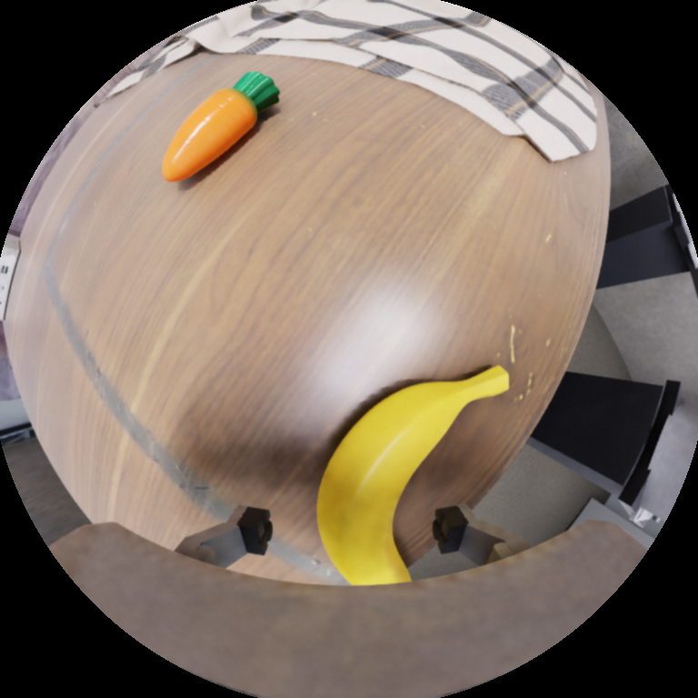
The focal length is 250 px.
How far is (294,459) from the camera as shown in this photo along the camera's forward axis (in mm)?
121

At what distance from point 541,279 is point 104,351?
11.89 inches

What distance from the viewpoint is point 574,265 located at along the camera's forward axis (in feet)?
0.388

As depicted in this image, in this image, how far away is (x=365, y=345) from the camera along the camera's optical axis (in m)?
0.119

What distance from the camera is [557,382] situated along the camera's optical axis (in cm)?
12.0

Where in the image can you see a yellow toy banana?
[362, 523]

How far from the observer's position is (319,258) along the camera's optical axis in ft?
0.387

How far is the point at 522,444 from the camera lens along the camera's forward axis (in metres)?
0.121

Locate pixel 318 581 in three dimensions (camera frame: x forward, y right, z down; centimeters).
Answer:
(12.4, -2.2, 16.9)

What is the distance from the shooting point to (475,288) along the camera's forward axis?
11.9 centimetres

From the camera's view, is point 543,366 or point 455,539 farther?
point 543,366

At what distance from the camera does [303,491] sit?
12.1 cm

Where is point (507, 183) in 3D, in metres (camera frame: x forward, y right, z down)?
(0.117, 0.106, -0.111)

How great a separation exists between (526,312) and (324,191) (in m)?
0.135

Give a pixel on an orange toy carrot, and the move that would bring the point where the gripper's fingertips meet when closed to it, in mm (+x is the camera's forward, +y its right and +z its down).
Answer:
(197, 150), offset (-6, -88, -194)

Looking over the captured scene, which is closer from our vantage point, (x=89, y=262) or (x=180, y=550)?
(x=180, y=550)

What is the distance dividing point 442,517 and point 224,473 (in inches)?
4.71

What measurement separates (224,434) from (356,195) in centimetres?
15.0
